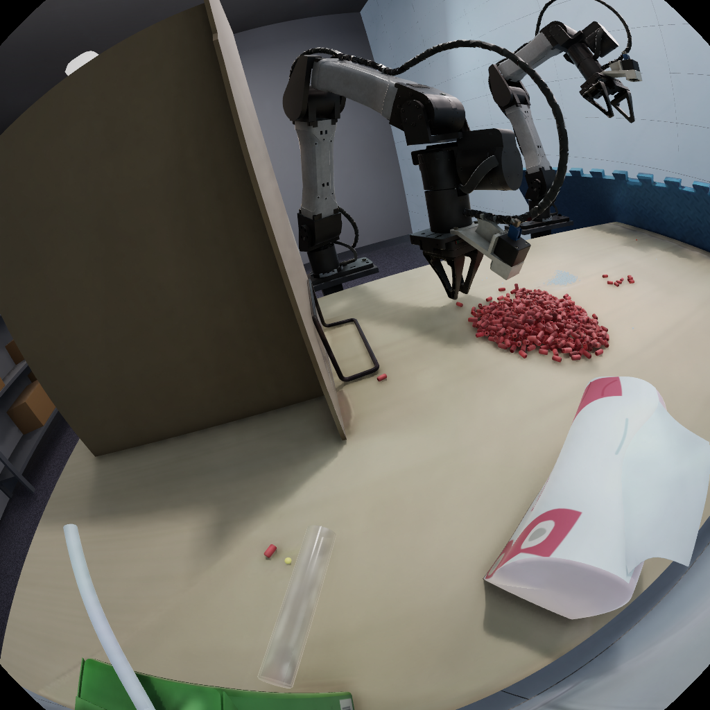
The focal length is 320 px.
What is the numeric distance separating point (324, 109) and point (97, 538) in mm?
680

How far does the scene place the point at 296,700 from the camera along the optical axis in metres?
0.065

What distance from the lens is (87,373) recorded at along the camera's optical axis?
0.284m

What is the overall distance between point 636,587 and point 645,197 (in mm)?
896

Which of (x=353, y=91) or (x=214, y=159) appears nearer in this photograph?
(x=214, y=159)

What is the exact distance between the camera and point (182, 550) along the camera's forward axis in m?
0.213

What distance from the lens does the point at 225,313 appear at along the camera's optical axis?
11.31 inches

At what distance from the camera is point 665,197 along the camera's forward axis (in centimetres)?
45.8

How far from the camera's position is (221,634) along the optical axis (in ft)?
0.488

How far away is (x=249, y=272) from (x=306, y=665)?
303mm

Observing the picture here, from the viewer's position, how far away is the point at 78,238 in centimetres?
21.6

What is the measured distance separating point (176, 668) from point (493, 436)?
0.308 metres

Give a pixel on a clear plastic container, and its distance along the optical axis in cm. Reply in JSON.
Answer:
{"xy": [279, 659], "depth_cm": 12.0}

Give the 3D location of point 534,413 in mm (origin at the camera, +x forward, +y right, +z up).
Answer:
(256, 160, -52)

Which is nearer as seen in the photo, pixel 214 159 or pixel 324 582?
pixel 324 582

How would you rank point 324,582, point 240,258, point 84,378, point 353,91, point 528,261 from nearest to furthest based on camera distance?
1. point 324,582
2. point 240,258
3. point 84,378
4. point 353,91
5. point 528,261

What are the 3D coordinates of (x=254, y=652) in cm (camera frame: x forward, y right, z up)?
(13.8, -6.4, -18.9)

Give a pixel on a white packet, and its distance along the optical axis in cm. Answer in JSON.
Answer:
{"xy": [611, 478], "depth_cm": 11.3}

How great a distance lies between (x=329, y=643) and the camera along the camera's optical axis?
0.141 m
